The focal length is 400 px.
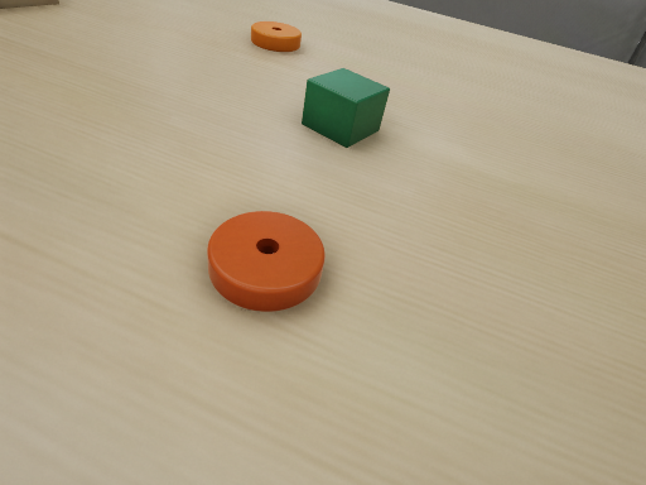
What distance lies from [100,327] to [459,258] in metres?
0.122

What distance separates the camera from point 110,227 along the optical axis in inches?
5.41

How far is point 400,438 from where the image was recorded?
3.94 inches

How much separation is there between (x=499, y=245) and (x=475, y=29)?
0.373 metres

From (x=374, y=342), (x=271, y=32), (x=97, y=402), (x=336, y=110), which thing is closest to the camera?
(x=97, y=402)

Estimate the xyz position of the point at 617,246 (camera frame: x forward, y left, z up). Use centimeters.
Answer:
(17.6, -12.8, -0.2)

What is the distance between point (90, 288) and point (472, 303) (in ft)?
0.396

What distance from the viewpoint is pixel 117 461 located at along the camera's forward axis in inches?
3.42

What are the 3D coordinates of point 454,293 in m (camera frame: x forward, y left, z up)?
(0.140, -0.046, -0.018)

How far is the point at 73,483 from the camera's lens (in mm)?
83

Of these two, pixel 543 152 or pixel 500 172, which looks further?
pixel 543 152

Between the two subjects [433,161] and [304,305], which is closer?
[304,305]

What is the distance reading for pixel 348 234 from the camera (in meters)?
0.154

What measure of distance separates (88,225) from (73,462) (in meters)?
0.078

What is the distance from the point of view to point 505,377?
0.387 feet

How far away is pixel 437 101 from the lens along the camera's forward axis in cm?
26.8

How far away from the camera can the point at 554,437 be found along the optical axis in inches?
4.20
